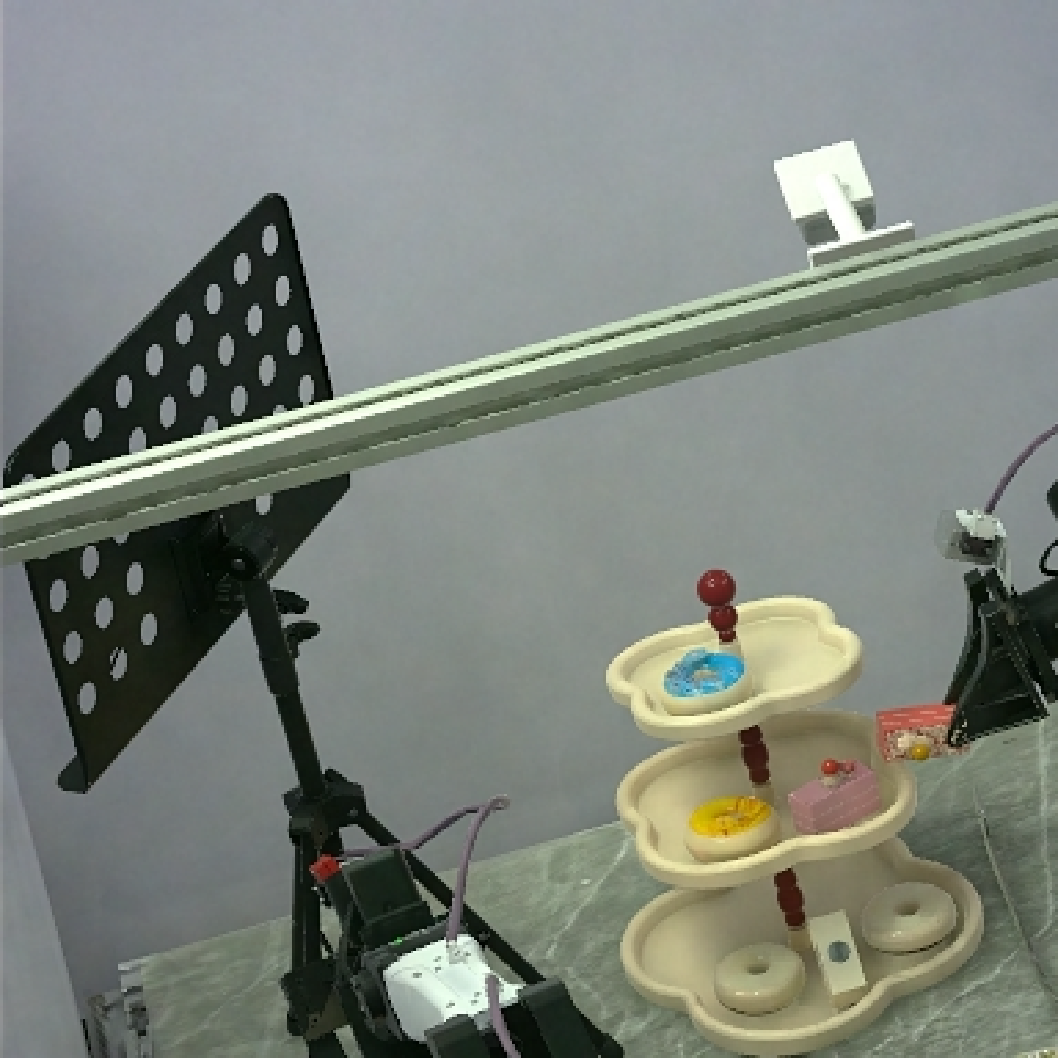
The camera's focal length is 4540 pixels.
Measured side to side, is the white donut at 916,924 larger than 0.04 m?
yes
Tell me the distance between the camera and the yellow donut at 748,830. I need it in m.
3.41
